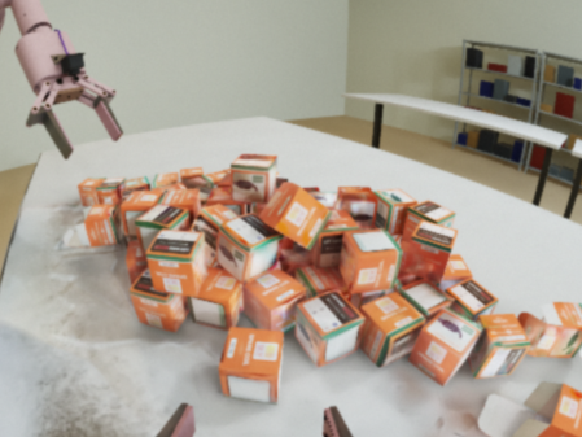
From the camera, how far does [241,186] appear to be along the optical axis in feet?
1.263

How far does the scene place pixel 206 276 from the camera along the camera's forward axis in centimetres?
33.3

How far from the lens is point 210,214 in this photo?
0.361 meters

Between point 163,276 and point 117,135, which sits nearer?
point 163,276

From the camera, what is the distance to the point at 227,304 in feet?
1.006

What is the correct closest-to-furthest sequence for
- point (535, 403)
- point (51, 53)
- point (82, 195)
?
point (535, 403) < point (51, 53) < point (82, 195)

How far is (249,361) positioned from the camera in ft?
0.786

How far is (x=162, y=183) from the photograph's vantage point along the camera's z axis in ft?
1.907

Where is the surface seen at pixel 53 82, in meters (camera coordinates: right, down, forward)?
(-0.300, -0.166, 0.293)

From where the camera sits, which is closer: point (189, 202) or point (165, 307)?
point (165, 307)

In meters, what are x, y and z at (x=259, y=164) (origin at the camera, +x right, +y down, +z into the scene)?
(-0.038, -0.066, 0.380)

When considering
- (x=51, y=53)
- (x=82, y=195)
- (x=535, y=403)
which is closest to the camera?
(x=535, y=403)

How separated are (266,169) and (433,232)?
0.689ft

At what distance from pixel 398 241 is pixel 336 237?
0.130m

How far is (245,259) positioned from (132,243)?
178mm

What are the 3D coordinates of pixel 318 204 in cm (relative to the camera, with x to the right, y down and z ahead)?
(2.8, -1.5, 32.5)

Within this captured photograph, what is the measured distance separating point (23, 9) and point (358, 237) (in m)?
0.549

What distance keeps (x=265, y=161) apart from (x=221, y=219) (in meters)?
0.092

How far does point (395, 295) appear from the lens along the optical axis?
0.316 m

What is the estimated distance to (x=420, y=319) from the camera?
0.282 m

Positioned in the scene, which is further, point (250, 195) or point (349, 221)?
point (250, 195)

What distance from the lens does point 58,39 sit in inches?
11.90

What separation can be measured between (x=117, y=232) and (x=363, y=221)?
14.88 inches
